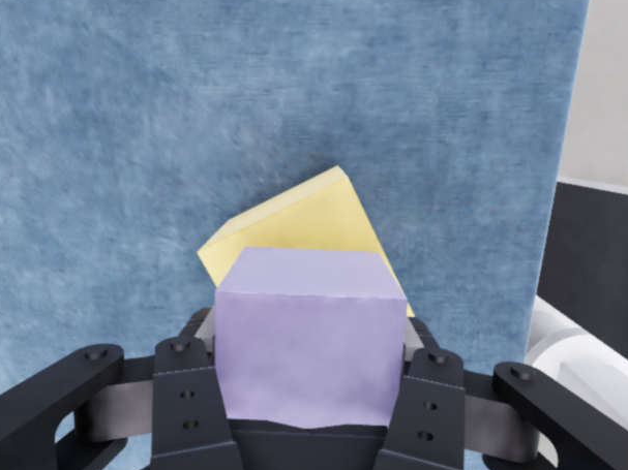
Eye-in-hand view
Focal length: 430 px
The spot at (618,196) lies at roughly 420 mm from the camera.
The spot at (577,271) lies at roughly 467 mm from the camera.
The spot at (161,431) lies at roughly 69 mm from the camera.
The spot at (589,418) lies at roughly 87 mm from the camera.
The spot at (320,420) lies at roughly 119 mm from the camera.
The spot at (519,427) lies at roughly 99 mm from the camera.
